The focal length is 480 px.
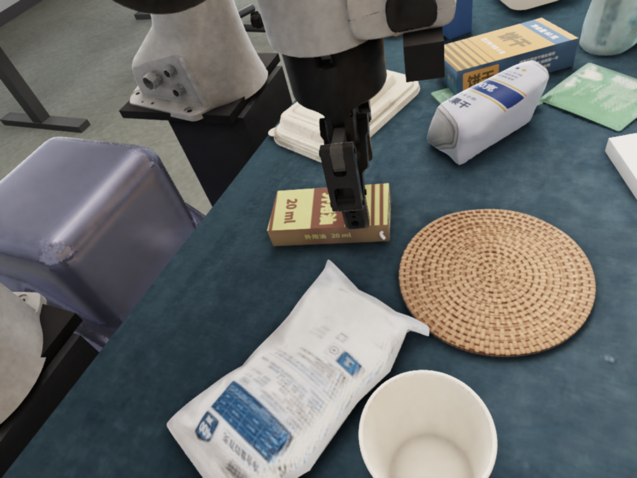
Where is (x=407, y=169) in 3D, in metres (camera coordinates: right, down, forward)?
(0.099, -0.077, 0.527)

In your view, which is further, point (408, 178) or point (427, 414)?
point (408, 178)

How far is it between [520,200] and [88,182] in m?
0.50

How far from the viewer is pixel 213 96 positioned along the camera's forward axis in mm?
671

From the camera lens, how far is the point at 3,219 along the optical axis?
57.0 centimetres

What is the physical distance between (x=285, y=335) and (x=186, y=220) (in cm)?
36.9

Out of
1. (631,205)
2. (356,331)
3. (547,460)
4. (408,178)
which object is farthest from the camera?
(408,178)

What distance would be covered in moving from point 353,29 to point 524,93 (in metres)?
0.27

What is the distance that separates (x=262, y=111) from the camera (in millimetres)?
718

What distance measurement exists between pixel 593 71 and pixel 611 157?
15.4 centimetres

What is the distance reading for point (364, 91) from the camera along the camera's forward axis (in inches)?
13.51

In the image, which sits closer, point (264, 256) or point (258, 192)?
point (264, 256)

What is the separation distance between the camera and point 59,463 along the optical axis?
0.38 metres

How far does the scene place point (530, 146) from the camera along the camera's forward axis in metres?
0.51

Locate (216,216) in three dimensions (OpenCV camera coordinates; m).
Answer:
(-0.116, -0.026, 0.540)

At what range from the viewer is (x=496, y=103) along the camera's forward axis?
48.5cm

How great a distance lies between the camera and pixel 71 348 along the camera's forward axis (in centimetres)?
45.9
